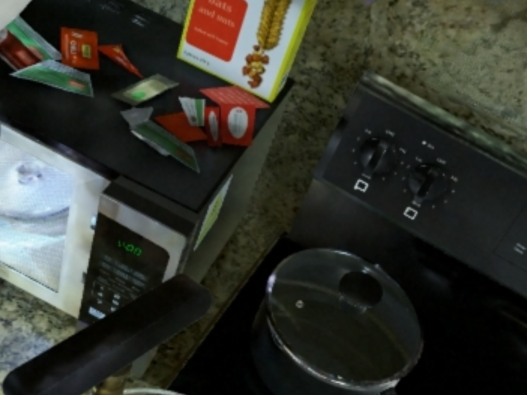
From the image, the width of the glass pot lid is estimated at 202 mm.
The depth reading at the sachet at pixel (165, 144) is 763 mm.
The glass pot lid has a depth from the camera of 835 mm.
